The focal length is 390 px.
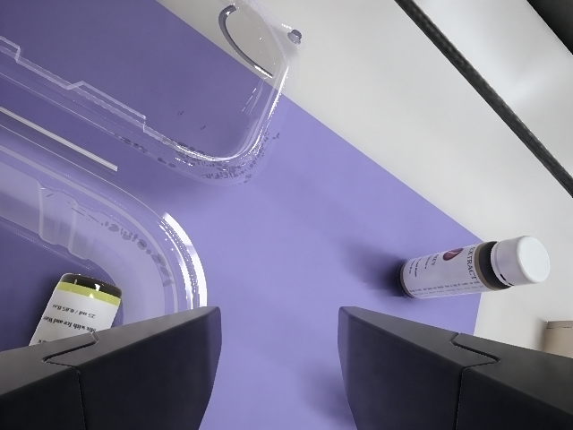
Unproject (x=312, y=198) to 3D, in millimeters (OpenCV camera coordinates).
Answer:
(15, -10, 224)

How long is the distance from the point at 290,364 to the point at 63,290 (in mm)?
109

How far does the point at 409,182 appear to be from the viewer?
0.866 feet

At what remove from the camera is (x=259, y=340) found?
18.9 cm

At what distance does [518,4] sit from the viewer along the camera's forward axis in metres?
0.395

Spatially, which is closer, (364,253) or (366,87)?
(364,253)

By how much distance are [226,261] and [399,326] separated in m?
0.140

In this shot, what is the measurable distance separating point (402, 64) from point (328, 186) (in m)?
0.132

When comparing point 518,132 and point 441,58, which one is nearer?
point 441,58

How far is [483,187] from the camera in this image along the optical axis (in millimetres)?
295

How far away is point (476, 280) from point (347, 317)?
0.133 metres

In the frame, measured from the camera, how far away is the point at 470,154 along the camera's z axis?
0.981 feet

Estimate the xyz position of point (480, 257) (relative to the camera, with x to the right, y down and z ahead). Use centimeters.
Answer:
(9.1, 2.0, 18.2)

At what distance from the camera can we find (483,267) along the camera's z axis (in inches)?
7.06

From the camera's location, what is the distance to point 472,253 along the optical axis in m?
0.187

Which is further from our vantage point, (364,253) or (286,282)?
(364,253)

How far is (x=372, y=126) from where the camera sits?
10.37 inches
